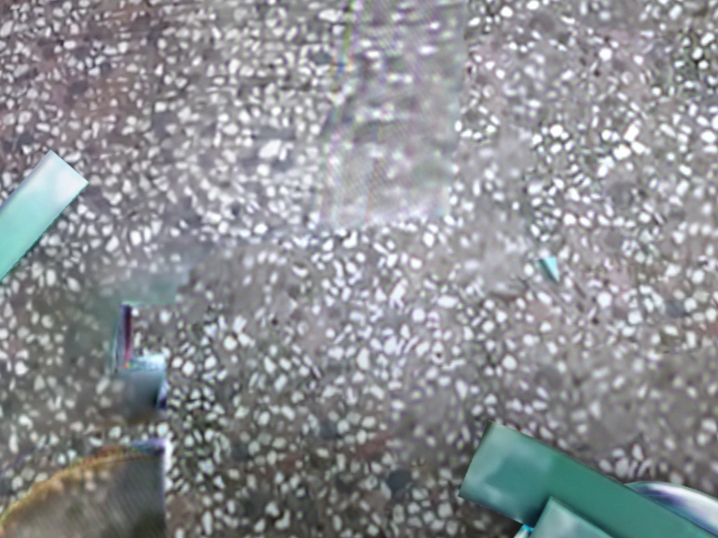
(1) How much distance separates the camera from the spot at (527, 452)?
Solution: Maybe 0.192 m.
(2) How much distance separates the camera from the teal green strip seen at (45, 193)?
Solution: Maybe 0.240 m.
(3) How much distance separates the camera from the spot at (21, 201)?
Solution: Maybe 0.241 m.
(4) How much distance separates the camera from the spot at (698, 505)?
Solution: Maybe 0.189 m.
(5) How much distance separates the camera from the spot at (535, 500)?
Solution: Maybe 0.189 m.
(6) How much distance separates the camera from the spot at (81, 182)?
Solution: Maybe 0.240 m.
